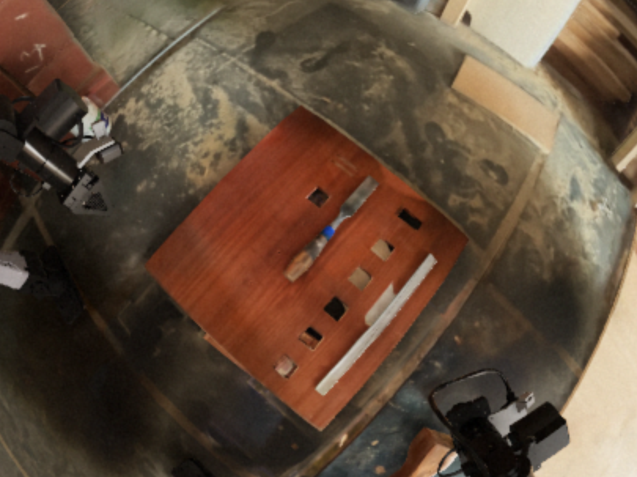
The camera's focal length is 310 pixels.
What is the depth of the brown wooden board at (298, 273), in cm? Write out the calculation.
Actual size ~ 48.4 cm
Edges: (228, 354), (389, 170)
Size in the image = sqrt((389 - 228)**2 + (354 - 170)**2) = 244 px
Depth = focal length * actual size / size in the image = 310 * 48.4 / 244 = 61.5 cm
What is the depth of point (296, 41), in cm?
71.9
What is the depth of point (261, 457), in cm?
52.7
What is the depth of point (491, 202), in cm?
62.9
